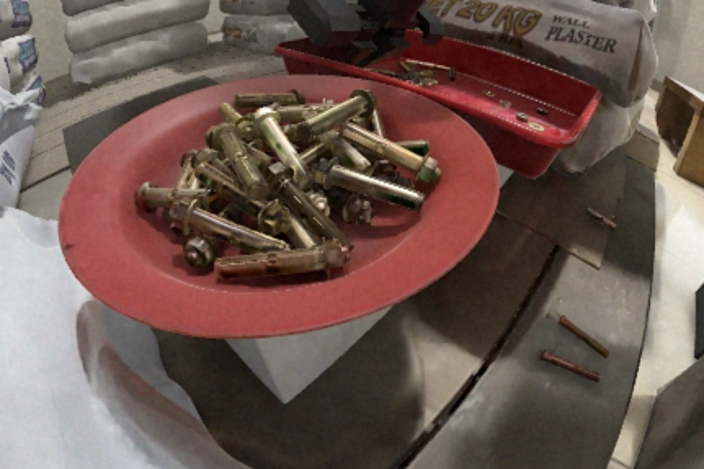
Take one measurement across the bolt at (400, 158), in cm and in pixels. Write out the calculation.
Real span: about 5.4 cm
Edge pixels: (338, 135), (439, 174)
Span in pixels = sqrt((439 - 338)^2 + (174 - 135)^2) = 108 px
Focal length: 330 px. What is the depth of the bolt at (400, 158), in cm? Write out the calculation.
Depth = focal length * real span / span in pixels = 330 * 5.4 / 108 = 16.5 cm
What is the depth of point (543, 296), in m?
0.252
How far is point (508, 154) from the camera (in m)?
0.206
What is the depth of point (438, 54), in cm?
43.1
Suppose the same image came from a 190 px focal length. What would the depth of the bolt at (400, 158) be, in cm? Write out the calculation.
Depth = focal length * real span / span in pixels = 190 * 5.4 / 108 = 9.5 cm
